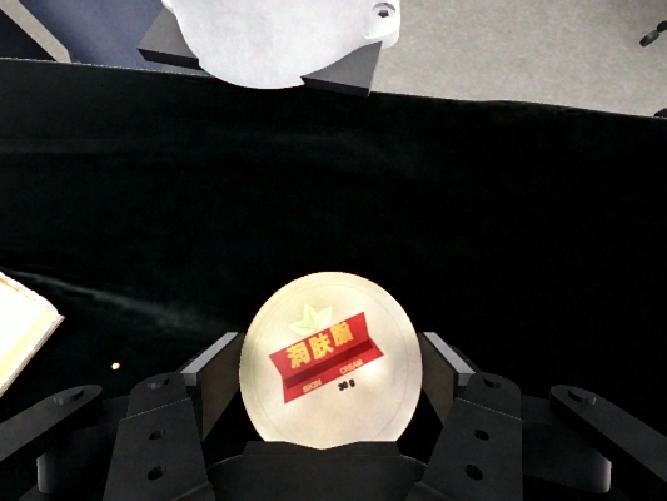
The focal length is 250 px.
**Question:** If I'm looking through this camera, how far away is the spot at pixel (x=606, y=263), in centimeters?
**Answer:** 13.1 cm from the camera.

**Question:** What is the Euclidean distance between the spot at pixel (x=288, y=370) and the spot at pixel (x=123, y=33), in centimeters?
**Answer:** 44.5 cm or so.

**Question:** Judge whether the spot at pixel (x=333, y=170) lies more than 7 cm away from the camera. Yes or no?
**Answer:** yes

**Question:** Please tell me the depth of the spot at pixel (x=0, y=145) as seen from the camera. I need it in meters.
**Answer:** Its depth is about 0.172 m.

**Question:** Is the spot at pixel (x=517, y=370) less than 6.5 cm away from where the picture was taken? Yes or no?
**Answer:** no

